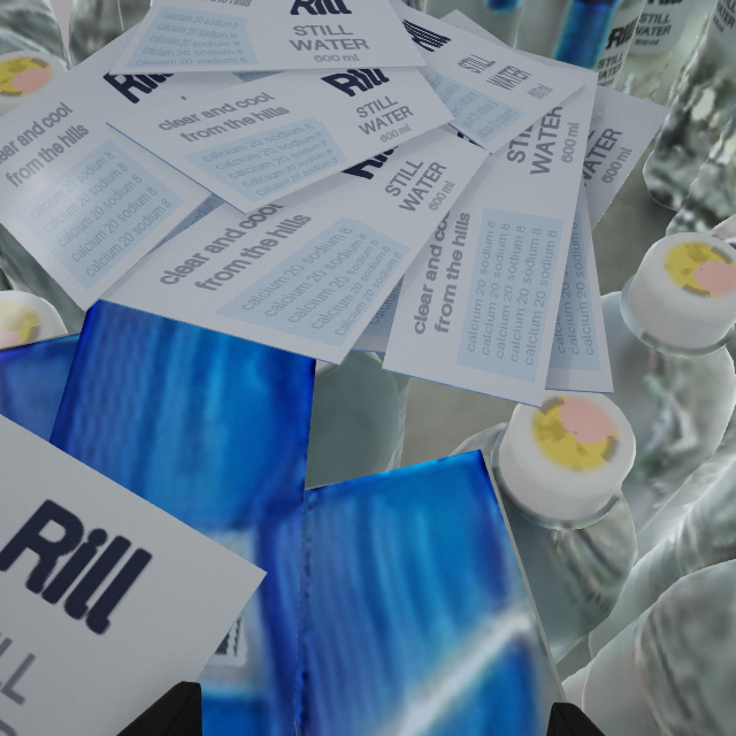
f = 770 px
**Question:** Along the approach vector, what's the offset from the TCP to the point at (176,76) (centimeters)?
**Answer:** Still 13.0 centimeters.

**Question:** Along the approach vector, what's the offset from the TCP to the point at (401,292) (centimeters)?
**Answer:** Still 8.1 centimeters.

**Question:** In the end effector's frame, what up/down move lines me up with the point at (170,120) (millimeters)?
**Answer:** The TCP, moving up or down in the gripper's frame to center on the point at (170,120), needs to go 76 millimeters up.

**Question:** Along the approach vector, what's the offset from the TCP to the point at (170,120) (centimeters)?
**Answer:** Still 11.4 centimeters.

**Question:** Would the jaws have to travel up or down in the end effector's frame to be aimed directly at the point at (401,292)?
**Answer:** In the gripper's frame, the vertical direction toward the point at (401,292) is up.

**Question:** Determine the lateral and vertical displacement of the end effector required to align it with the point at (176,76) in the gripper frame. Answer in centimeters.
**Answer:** The gripper should go 5.8 centimeters to the left and 8.7 centimeters up.

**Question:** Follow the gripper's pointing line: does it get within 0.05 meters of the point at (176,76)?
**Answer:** no

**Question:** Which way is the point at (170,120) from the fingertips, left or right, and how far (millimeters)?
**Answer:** Approximately 55 millimeters to the left.

